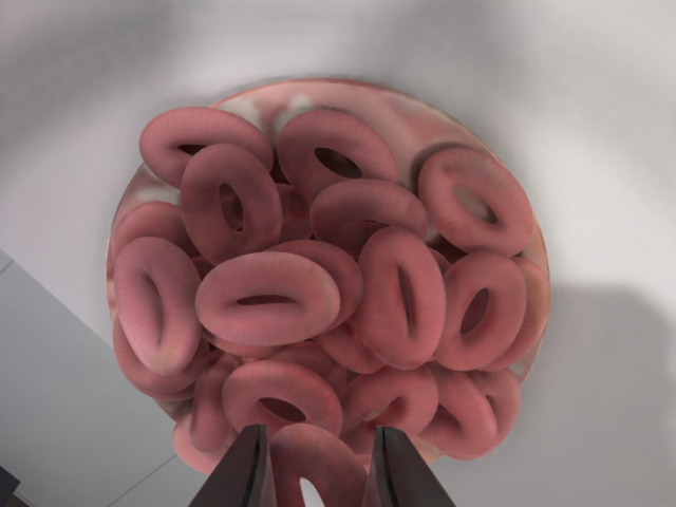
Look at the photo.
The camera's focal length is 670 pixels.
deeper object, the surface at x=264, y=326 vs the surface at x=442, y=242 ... the surface at x=442, y=242
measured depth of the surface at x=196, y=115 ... 0.130 m
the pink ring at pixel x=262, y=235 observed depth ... 0.129 m
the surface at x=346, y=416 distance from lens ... 0.144 m
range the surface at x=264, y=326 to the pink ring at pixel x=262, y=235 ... 0.019 m
